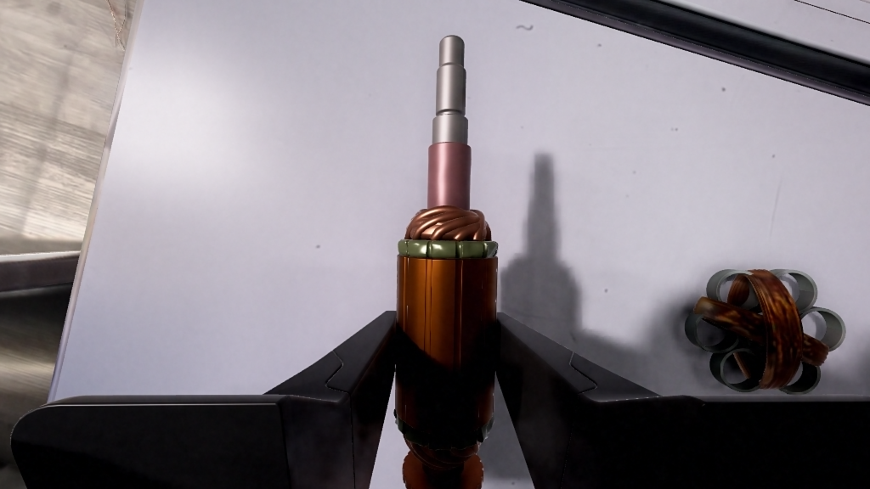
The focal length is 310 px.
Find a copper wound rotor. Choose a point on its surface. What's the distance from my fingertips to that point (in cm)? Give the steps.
Where the fingertips would meet: at (438, 326), depth ≈ 10.9 cm
Copper wound rotor: at (439, 271), depth ≈ 8.4 cm
Forward = object depth − fingertip depth = 8.4 − 10.9 = -2.5 cm
Right of the fingertips ≈ 0.0 cm
Down from the fingertips ≈ -2.1 cm
Straight-line distance = √(forward² + right² + down²) = √((-2.5)² + 0.0² + (-2.1)²) = 3.3 cm
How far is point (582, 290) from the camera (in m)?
0.162
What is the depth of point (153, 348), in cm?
15.7
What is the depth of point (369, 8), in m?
0.153
